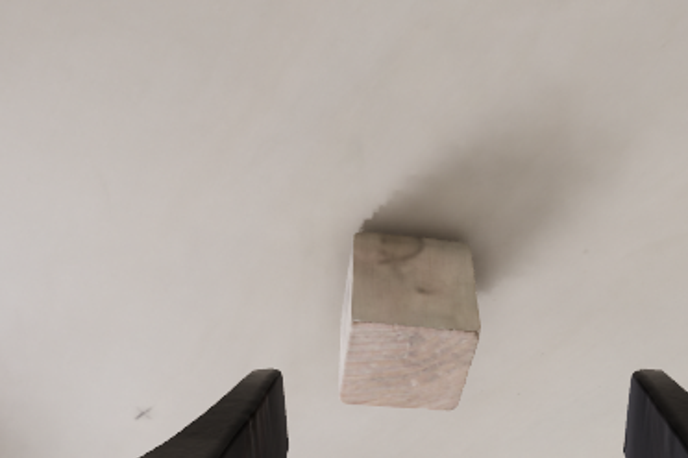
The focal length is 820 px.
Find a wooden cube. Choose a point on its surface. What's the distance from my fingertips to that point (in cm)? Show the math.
Where the fingertips would meet: at (456, 417), depth ~ 17.7 cm
Wooden cube: at (437, 314), depth ~ 24.1 cm
Ahead = object depth - fingertip depth = 24.1 - 17.7 = 6.4 cm
Right of the fingertips ~ -0.5 cm
Down from the fingertips ~ -1.6 cm
Distance = sqrt(ahead**2 + right**2 + down**2) = sqrt(6.4**2 + (-0.5)**2 + (-1.6)**2) = 6.6 cm
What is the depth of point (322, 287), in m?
0.28
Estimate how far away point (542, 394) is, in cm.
32.6
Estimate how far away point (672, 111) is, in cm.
24.3
